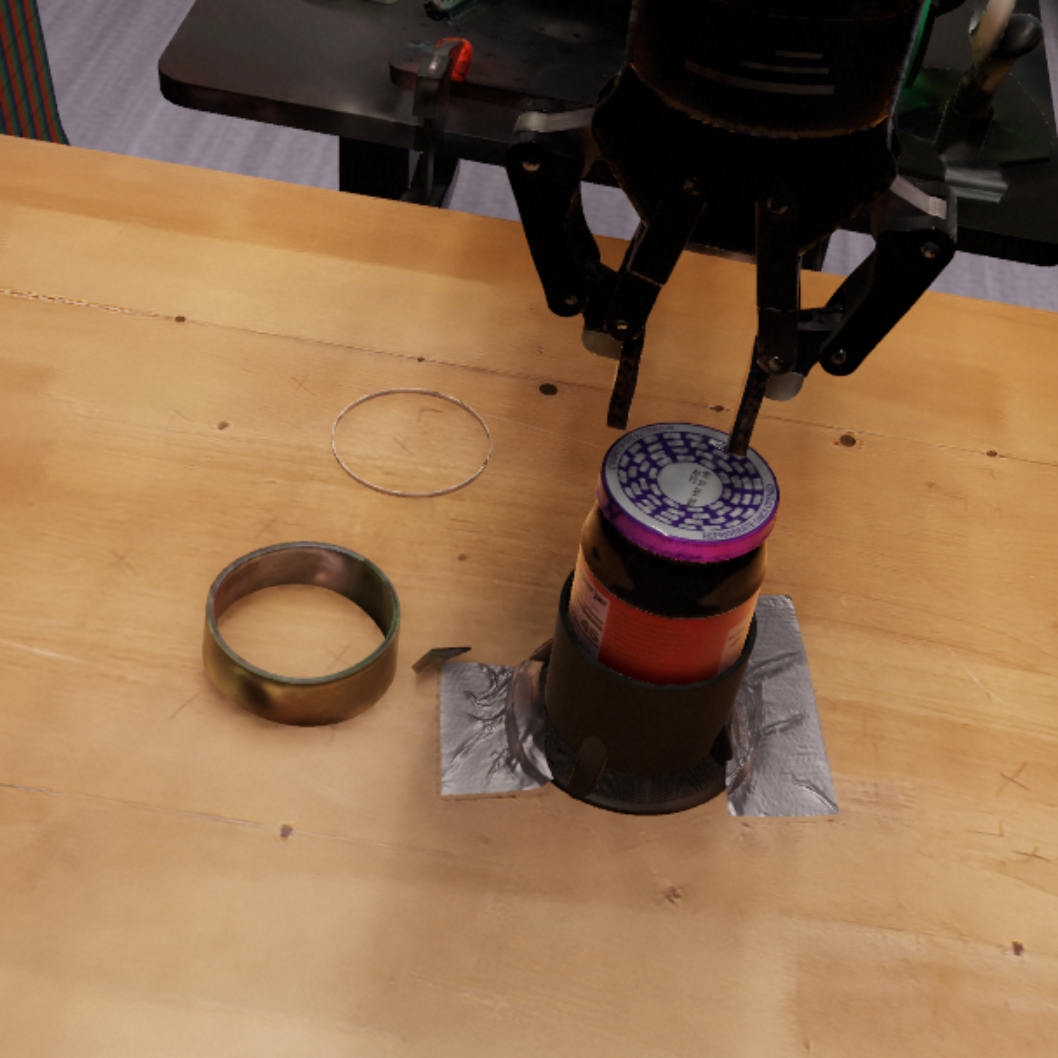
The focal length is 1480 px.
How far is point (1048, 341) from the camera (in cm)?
85.6
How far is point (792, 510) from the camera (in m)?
0.736
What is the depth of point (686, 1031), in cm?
54.5
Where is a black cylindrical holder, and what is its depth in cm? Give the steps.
Location: (609, 745)
Opposite edges: (442, 673), (817, 714)
Size in pixels = √((817 − 442)² + (714 − 673)²) = 377 px
Real size ≈ 16.5 cm
Depth = focal length × real size / size in pixels = 1480 × 16.5 / 377 = 64.8 cm
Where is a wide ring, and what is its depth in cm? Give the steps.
Location: (321, 700)
Opposite edges: (203, 626), (398, 640)
Size in pixels = √((398 − 203)² + (640 − 626)²) = 196 px
Real size ≈ 7.9 cm
Depth = focal length × real size / size in pixels = 1480 × 7.9 / 196 = 59.7 cm
